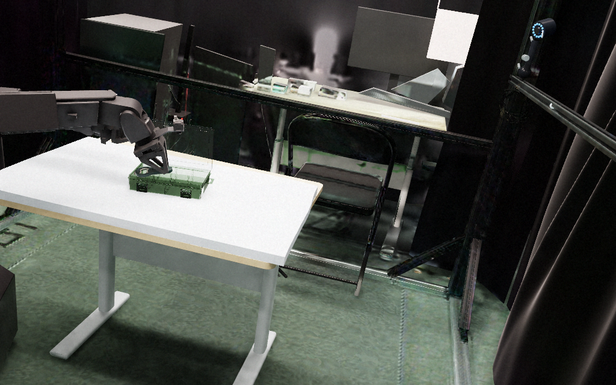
Operator: Camera-to-pixel (530, 317) range?
Options: 2.5 ft | 5.1 ft
Robot: 5.1 ft
Operator: Given pixel (135, 151) and the folding chair at (320, 128), return the one closer to the camera.
Options: pixel (135, 151) | the folding chair at (320, 128)
Robot: pixel (135, 151)
Operator: Does the gap between the lens and pixel (392, 163) exceed 5 ft?
Options: No | Yes
Robot: Yes
Operator: Is pixel (9, 256) at less than 14 ft from the camera?
Options: No | Yes
Robot: Yes
Operator: What's the camera's distance to pixel (50, 241)?
Options: 4.7 ft | 7.5 ft
Robot: 7.5 ft
Operator: If I'm looking through this camera, how far away is pixel (458, 97)?
Options: 13.6 ft | 7.5 ft
Robot: 7.5 ft
Operator: I need to know if pixel (367, 234) is closer than 6 ft to the camera.
Options: Yes | No
Robot: No
